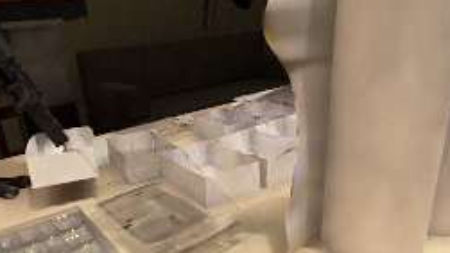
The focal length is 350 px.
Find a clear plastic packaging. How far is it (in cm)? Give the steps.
Pixel: (212, 209)
Edges: (140, 149), (208, 233)
Size in pixels = sqrt((208 - 140)^2 + (233 - 149)^2) = 108 px
Physical size ≈ 12.1 cm
Depth = focal length * physical size / size in pixels = 350 * 12.1 / 108 = 39.2 cm
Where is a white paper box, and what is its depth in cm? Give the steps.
Pixel: (76, 165)
Edges: (27, 162), (94, 150)
Size in pixels = sqrt((94 - 27)^2 + (162 - 150)^2) = 68 px
Physical size ≈ 8.3 cm
Depth = focal length * physical size / size in pixels = 350 * 8.3 / 68 = 42.7 cm
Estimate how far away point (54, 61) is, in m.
1.011
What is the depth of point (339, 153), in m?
0.290
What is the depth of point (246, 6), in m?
0.966
